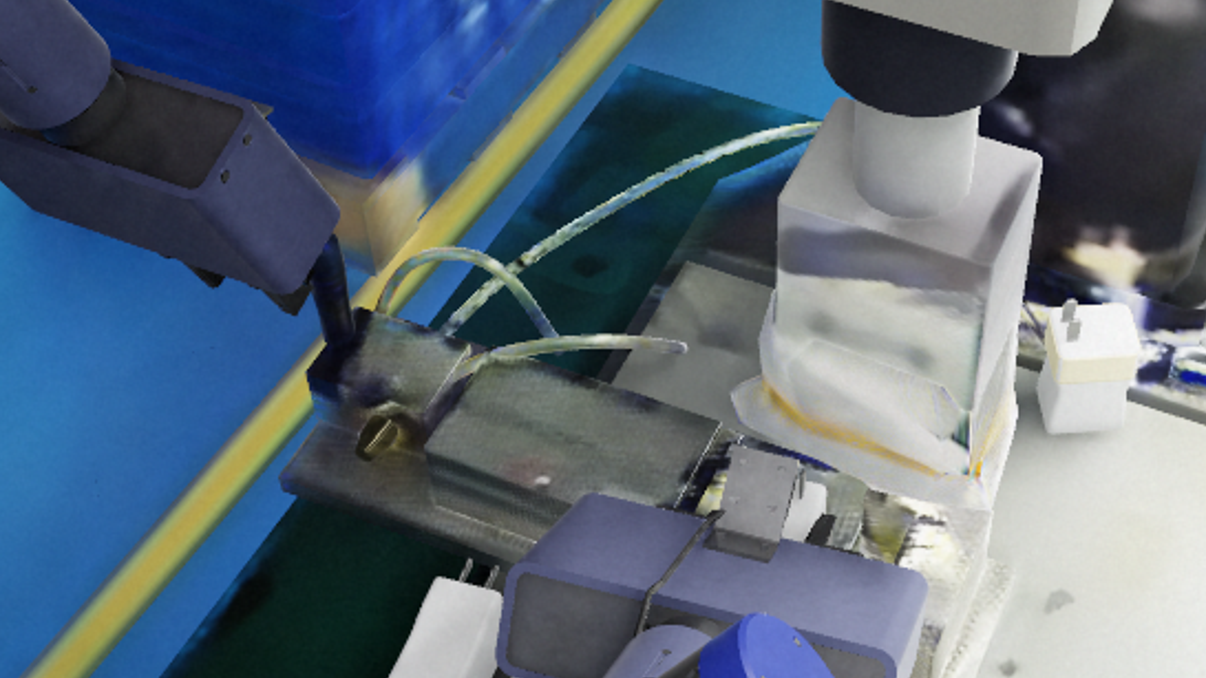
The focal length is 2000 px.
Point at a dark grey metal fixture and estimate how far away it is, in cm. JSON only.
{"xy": [409, 471], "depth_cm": 98.7}
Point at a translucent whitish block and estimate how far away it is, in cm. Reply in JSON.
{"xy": [853, 394], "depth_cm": 77.3}
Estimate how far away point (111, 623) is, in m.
2.020
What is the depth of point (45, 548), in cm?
208.1
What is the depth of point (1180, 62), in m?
0.956
